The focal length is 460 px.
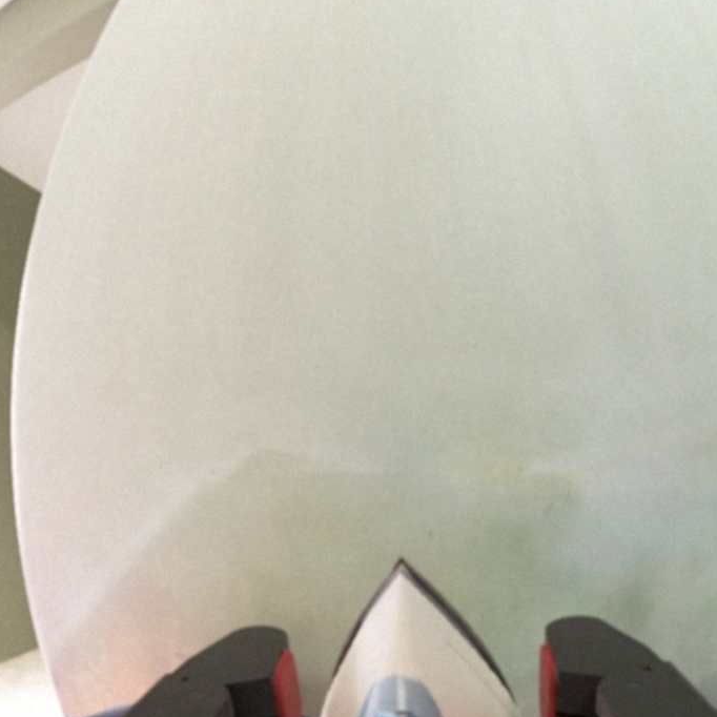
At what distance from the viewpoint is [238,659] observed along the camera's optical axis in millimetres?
142

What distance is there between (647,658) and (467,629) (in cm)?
8.0

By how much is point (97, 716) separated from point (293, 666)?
304 millimetres

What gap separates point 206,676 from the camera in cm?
12.8

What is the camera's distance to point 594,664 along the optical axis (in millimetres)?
113

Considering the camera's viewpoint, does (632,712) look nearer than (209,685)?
Yes

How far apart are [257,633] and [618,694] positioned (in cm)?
13.8

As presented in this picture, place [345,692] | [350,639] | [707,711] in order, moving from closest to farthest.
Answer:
[707,711]
[345,692]
[350,639]

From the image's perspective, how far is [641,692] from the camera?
0.088 meters

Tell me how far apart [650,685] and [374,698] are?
8.3cm

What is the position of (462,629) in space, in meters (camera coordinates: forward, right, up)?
(0.171, 0.040, -0.115)

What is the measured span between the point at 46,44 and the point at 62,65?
0.291 ft

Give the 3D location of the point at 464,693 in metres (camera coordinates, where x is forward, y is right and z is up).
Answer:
(0.129, 0.032, -0.117)

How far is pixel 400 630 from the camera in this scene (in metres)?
0.135

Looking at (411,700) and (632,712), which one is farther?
(411,700)

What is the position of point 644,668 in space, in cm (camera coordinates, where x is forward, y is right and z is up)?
(10.2, 8.5, -9.9)

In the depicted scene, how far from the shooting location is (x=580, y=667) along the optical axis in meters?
0.114

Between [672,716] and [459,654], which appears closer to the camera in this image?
[672,716]

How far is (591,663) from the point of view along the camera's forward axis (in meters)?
0.115

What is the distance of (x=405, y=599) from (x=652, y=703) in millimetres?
92

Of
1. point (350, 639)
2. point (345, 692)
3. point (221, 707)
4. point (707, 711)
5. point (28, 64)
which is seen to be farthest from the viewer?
point (28, 64)

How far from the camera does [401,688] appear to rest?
0.116 meters

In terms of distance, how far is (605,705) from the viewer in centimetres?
8.9
